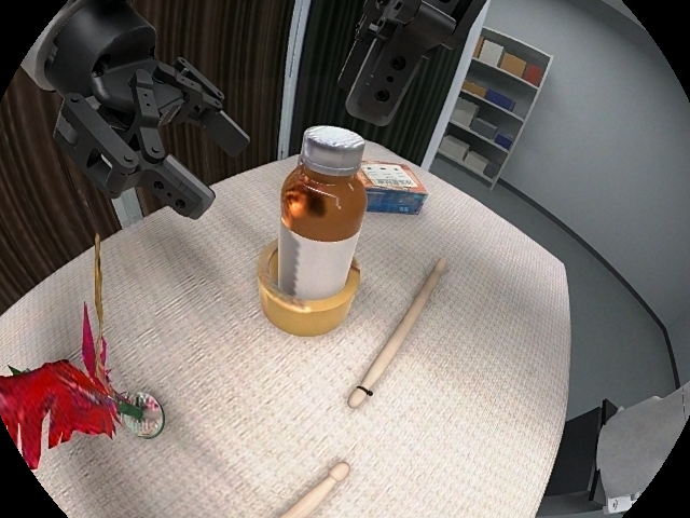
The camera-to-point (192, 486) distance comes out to 0.122 meters.
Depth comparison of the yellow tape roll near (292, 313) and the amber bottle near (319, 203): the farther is the yellow tape roll.
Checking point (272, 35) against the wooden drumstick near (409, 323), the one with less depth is the wooden drumstick near (409, 323).
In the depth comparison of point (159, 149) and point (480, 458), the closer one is point (159, 149).
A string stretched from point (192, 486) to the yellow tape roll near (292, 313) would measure 0.174 meters.
